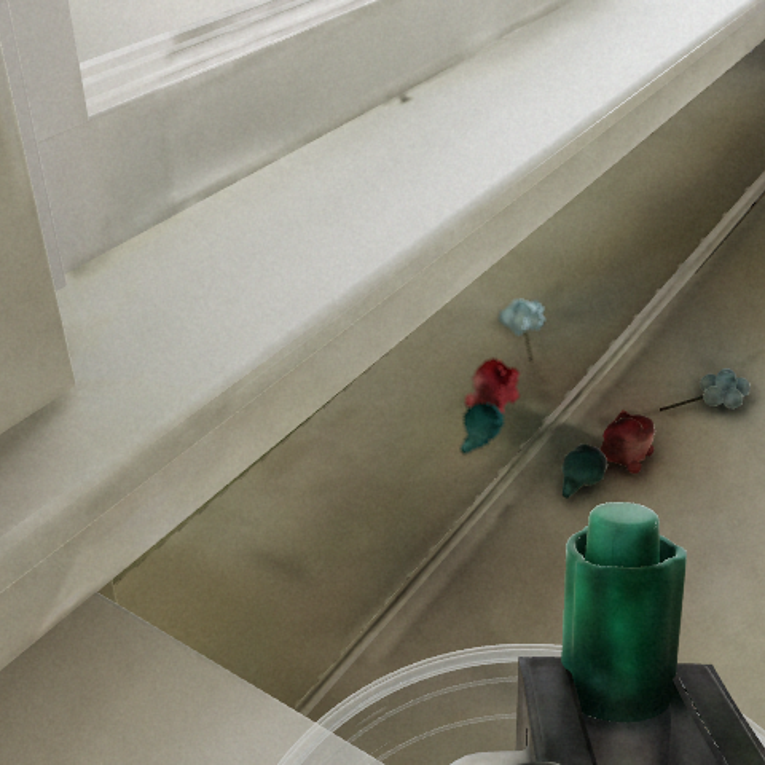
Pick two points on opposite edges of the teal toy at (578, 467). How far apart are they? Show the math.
Real size: about 3.0 cm
Edge pixels: (564, 476), (603, 455)
Size in pixels = sqrt((603 - 564)^2 + (476 - 455)^2) = 44 px
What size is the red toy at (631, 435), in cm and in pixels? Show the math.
Real size: about 3.7 cm
Edge pixels: (617, 463), (642, 416)
Size in pixels = sqrt((642 - 617)^2 + (463 - 416)^2) = 53 px
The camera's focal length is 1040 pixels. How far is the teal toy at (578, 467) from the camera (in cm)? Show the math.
Distance from the camera = focal length * real size / size in pixels = 1040 * 3.0 / 44 = 70.9 cm
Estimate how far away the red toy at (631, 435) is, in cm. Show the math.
Distance from the camera = focal length * real size / size in pixels = 1040 * 3.7 / 53 = 72.6 cm
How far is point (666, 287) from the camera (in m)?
0.872
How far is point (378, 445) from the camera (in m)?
0.513
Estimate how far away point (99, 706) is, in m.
0.304
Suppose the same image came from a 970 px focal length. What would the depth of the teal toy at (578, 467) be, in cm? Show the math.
Distance from the camera = focal length * real size / size in pixels = 970 * 3.0 / 44 = 66.1 cm
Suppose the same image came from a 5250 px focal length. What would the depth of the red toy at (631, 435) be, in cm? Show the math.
Distance from the camera = focal length * real size / size in pixels = 5250 * 3.7 / 53 = 366.5 cm
